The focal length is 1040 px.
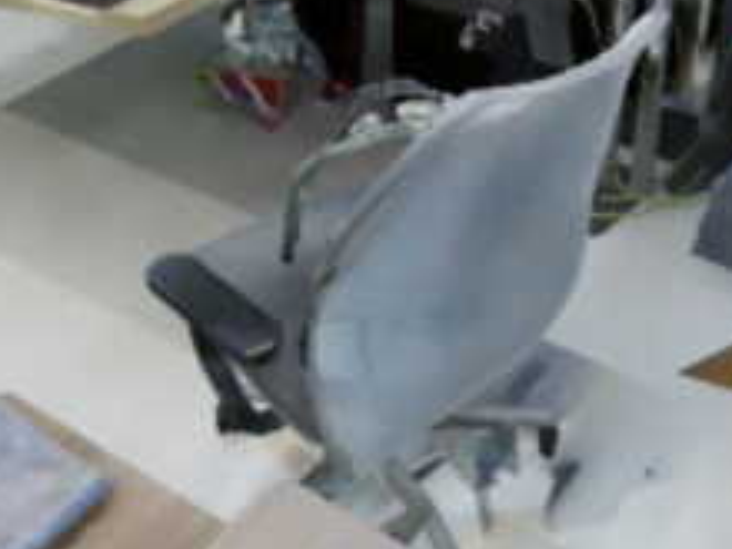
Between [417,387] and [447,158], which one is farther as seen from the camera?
[417,387]

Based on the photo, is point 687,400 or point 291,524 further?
point 687,400

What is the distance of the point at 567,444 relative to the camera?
1.955 metres

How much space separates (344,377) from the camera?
133.3cm

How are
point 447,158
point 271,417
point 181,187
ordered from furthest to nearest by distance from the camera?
point 181,187, point 271,417, point 447,158

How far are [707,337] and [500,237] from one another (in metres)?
1.051

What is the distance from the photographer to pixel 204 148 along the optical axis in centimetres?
279.4

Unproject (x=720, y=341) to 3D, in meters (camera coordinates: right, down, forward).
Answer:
(0.738, 0.137, 2.129)

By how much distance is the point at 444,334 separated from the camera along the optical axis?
133.5 cm

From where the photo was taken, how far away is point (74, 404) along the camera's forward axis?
2119 mm

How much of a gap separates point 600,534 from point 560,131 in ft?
2.974

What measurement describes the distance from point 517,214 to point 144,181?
1637 millimetres

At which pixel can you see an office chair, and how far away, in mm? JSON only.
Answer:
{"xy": [467, 304], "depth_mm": 1325}

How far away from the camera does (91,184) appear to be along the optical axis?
8.830ft

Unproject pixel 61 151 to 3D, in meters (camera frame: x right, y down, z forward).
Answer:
(-0.795, -0.332, 2.818)

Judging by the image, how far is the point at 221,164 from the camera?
8.954 feet

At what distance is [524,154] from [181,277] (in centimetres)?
48.3

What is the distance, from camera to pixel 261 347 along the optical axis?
1276 millimetres
